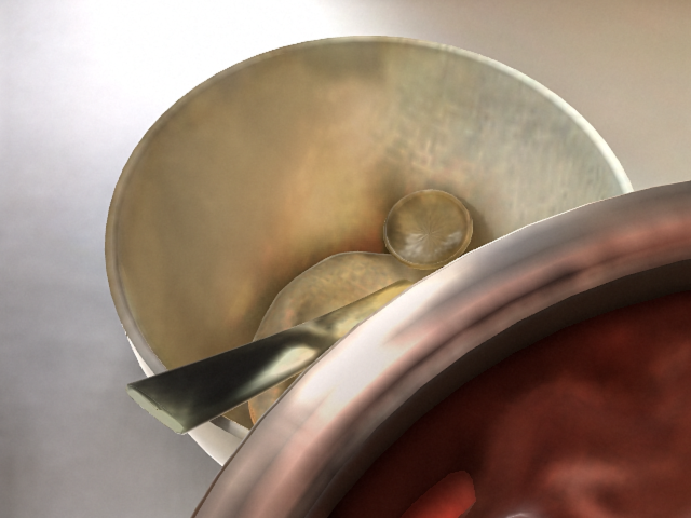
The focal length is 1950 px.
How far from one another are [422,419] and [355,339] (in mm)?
17

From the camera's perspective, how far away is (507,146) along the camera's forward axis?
413 mm

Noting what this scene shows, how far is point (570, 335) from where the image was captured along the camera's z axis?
1.014ft

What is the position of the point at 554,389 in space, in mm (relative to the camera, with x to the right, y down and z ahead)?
(32, 20, 303)

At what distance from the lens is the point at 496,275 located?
0.30 m

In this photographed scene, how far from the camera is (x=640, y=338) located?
1.020 ft

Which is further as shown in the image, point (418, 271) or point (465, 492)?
point (418, 271)

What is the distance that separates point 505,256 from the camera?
0.30m

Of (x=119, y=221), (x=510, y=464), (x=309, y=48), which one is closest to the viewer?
(x=510, y=464)

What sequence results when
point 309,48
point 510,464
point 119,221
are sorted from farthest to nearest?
point 309,48 > point 119,221 > point 510,464

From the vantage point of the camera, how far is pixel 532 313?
0.30 m

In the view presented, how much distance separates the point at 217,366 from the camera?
358 millimetres

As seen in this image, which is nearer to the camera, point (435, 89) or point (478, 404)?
point (478, 404)

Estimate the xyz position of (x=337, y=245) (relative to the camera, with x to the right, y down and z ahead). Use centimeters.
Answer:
(-0.2, -0.3, 43.4)

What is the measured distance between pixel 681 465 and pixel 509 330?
33 mm

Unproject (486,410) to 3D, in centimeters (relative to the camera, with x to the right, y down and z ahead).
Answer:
(2.2, 2.3, 30.1)

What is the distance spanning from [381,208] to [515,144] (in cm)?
3.7

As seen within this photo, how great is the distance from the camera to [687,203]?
0.31 metres

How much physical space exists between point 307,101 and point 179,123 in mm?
32

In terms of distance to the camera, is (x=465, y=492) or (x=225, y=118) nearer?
(x=465, y=492)

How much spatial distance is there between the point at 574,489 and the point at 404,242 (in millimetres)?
138

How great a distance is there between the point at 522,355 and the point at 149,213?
11.4 cm

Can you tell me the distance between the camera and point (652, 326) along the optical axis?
0.31 m
